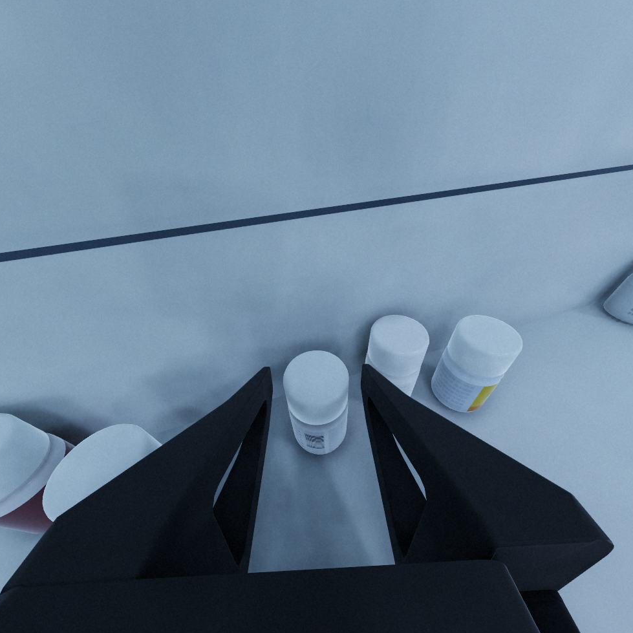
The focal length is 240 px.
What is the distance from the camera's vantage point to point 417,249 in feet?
0.364

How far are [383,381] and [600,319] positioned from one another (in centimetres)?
23.9

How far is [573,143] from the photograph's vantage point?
3.83 inches

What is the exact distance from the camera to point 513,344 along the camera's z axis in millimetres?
111

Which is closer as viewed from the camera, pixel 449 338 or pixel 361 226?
pixel 361 226

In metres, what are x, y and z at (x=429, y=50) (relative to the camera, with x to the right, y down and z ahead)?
(0.032, -0.075, 0.065)

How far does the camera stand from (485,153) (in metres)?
0.090

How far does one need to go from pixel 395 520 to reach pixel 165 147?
0.130 meters

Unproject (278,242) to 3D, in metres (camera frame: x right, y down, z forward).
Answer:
(-0.014, -0.028, 0.090)

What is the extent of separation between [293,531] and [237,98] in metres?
0.160

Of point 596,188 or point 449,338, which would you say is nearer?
point 596,188

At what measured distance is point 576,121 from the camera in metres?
0.091

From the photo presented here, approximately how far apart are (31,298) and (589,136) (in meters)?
0.219

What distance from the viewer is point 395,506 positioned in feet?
0.262

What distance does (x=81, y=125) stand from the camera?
0.189 feet

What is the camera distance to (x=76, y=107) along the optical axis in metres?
0.056

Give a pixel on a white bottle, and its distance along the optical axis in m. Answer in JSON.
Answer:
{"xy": [452, 387], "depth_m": 0.133}

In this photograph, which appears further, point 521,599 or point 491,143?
point 491,143
